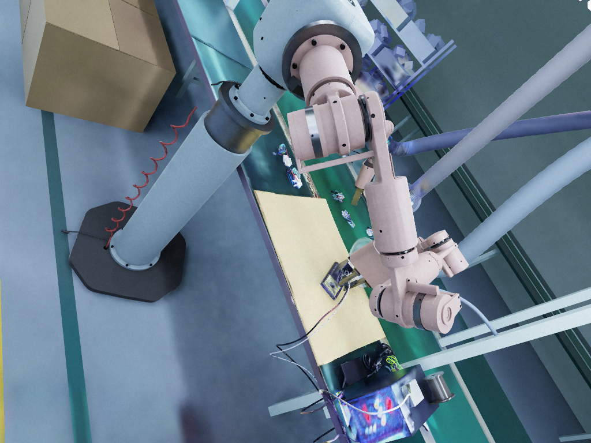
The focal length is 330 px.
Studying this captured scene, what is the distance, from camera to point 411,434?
2.578 ft

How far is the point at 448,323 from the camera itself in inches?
21.58

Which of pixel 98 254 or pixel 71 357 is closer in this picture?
pixel 71 357

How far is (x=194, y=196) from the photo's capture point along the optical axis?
108.3 centimetres

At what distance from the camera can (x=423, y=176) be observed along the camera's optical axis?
146.9cm

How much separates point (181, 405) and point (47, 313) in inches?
23.30

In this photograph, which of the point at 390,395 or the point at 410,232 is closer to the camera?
the point at 410,232

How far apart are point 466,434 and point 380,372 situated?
0.481 meters

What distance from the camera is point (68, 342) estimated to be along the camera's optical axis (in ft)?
3.738

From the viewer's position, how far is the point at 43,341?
43.16 inches

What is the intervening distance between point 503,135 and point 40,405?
6.745 ft

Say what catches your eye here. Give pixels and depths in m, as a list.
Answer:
- soldering iron stand (332, 271): 1.147 m
- small black box (349, 372): 0.924 m

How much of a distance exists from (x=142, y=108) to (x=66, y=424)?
1.423m

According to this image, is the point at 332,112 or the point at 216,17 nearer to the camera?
the point at 332,112

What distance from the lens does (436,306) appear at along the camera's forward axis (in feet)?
1.761

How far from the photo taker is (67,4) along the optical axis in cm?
135.8

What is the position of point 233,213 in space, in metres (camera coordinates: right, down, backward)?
(-0.384, -0.052, -2.025)

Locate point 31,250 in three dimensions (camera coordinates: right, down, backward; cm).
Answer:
(-97.9, 10.6, -121.2)
